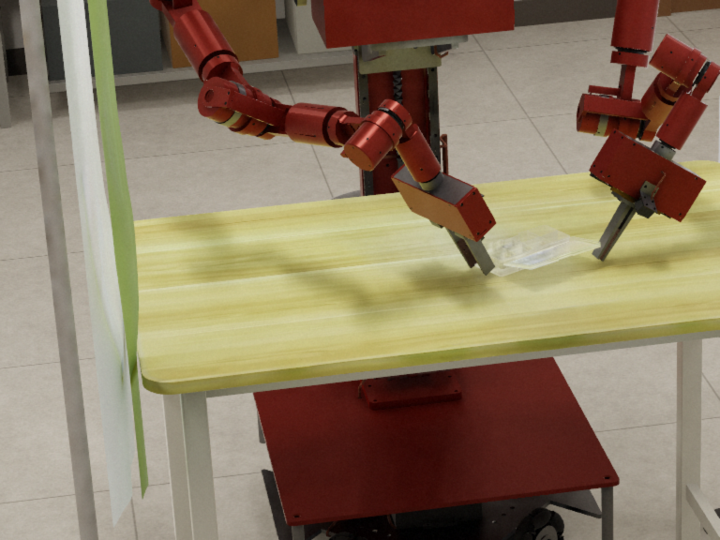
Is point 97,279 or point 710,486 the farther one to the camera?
point 710,486

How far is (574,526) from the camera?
4.202 metres

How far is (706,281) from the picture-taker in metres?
3.377

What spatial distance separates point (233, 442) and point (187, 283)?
1149mm

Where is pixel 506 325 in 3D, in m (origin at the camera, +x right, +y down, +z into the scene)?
(0.210, 0.080, 3.272)

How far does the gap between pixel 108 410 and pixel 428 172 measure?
0.576m

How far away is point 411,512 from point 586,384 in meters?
0.860

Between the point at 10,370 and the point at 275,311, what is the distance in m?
1.692

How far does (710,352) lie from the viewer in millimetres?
4835

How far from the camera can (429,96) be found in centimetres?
392.4

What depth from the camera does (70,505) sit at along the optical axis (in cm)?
436.6

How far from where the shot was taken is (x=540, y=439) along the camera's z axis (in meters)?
3.974

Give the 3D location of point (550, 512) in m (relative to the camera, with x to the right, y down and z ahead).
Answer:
(0.332, 0.421, 3.980)

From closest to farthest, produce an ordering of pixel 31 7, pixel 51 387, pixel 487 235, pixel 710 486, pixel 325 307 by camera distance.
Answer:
pixel 31 7
pixel 325 307
pixel 487 235
pixel 710 486
pixel 51 387

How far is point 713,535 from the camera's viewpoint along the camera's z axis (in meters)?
3.833

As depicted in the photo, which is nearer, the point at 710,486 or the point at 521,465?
the point at 521,465

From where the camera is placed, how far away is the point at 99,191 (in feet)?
10.976

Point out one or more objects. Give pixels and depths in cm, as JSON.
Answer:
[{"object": "clear plastic compartment box", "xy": [531, 253], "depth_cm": 344.2}, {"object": "white curtain", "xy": [77, 71], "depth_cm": 303.4}, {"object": "green curtain", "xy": [113, 150], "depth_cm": 305.3}]
